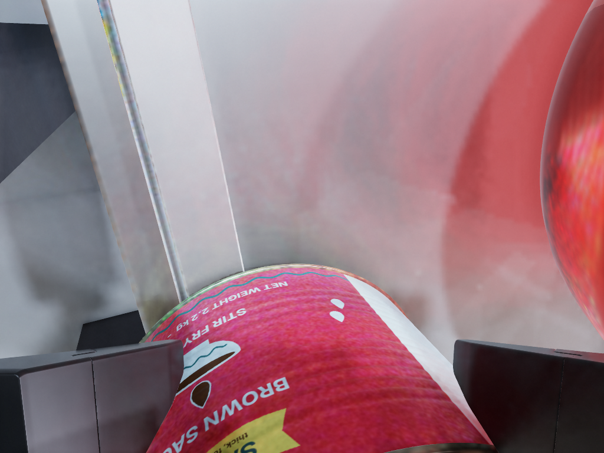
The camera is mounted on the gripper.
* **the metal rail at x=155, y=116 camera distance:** 0.19 meters
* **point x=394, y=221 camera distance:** 0.26 meters
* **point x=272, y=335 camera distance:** 0.16 meters
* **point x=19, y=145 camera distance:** 0.52 meters
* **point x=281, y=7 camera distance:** 0.21 meters
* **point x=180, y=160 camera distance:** 0.20 meters
